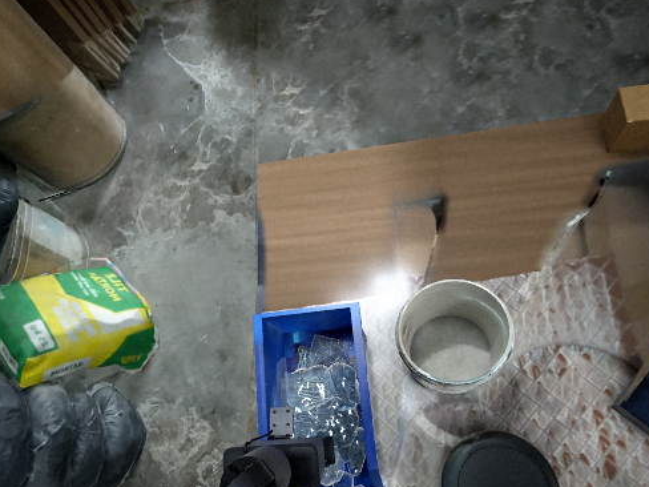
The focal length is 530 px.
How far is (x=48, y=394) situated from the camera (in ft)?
5.196

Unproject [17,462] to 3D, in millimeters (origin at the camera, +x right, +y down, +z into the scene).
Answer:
(-853, 609, 1409)

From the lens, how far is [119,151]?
2282 mm

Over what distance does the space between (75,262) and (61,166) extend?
410mm

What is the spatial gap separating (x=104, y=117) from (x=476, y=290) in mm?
1937

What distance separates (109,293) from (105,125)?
761 millimetres

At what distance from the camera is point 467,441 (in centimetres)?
77.2

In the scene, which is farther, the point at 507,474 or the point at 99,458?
the point at 99,458

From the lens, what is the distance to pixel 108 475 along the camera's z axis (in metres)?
1.714

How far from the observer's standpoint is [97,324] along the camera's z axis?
69.18 inches

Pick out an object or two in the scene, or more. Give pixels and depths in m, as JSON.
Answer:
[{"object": "tan drum", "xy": [51, 133], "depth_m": 1.940}, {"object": "blue plastic bin", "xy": [289, 325], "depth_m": 0.826}, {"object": "white bucket", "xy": [459, 316], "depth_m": 0.841}]

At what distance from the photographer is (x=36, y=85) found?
1.783 meters

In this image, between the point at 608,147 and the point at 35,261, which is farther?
the point at 35,261

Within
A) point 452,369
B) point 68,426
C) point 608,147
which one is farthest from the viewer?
point 68,426

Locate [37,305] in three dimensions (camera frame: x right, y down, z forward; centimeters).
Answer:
(-96.7, 20.9, 171.0)

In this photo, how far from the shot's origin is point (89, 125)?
6.806ft

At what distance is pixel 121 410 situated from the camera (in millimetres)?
1828

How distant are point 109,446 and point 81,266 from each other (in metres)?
0.740
